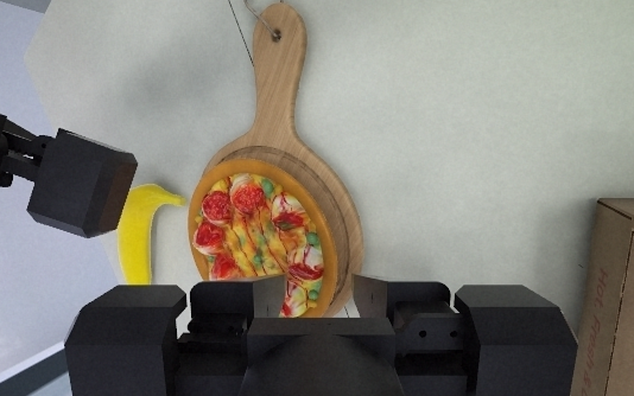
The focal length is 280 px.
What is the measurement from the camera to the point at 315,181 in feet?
0.727

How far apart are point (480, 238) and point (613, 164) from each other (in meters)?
0.076

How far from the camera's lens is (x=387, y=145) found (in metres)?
0.200

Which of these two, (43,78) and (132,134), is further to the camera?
(43,78)

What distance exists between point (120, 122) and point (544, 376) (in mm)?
436

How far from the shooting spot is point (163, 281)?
37.6cm

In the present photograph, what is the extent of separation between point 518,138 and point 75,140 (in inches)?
10.73

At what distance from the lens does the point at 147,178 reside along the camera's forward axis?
13.48 inches

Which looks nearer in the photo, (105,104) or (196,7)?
(196,7)

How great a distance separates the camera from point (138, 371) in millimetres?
94

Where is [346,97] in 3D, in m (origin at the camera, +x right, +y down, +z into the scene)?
(0.022, -0.074, 0.207)

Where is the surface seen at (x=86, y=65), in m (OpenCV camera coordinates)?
(-0.290, -0.166, 0.352)

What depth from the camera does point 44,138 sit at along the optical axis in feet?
0.590

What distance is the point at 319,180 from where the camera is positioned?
0.729ft

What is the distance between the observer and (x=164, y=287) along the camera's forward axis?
116 mm

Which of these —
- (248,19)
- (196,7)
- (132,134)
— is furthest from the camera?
(132,134)

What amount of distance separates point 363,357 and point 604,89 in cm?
18.1

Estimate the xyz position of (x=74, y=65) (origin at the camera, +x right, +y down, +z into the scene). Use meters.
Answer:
(-0.316, -0.172, 0.365)

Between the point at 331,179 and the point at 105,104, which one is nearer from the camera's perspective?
the point at 331,179

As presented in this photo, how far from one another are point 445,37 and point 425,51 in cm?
1.3

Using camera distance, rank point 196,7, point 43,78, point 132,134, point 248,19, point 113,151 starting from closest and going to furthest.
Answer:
point 113,151, point 248,19, point 196,7, point 132,134, point 43,78

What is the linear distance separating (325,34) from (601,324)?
242 mm

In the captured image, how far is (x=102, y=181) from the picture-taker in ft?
0.571
